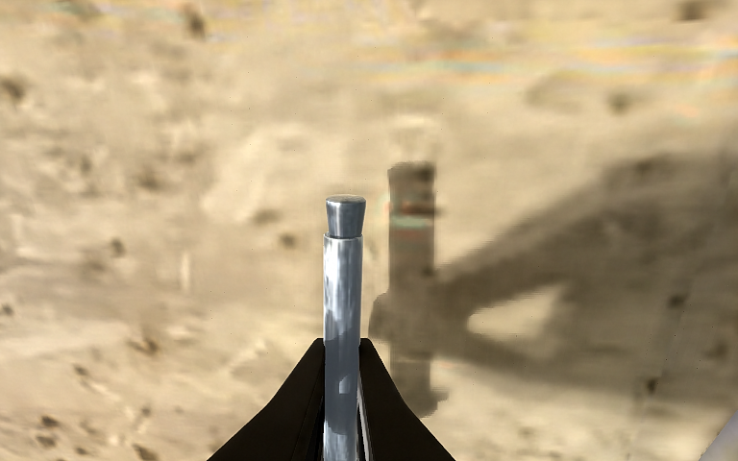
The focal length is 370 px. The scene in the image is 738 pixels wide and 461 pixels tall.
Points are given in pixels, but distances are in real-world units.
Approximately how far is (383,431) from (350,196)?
0.166ft

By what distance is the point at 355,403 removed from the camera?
0.326 feet

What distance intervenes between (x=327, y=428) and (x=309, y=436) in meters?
0.032

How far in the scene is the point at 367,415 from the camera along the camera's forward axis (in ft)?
0.215

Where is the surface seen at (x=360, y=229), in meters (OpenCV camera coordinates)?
(-0.002, 0.000, 0.088)

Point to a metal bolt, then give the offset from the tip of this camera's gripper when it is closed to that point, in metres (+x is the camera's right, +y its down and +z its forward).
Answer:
(337, 206), offset (0.000, -0.041, -0.021)

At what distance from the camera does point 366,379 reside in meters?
0.078

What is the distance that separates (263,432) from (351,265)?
0.128ft

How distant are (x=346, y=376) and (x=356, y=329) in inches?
0.49

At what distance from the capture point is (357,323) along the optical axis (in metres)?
0.094

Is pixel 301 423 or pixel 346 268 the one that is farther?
pixel 346 268

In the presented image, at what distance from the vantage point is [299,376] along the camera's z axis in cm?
7.9

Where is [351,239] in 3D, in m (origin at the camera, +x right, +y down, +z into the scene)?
(-0.004, 0.002, 0.086)

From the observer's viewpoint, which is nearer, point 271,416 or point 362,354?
point 271,416

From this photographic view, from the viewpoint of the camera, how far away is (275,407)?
67 mm

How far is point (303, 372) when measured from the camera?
8.1cm

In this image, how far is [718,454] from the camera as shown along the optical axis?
0.114 m
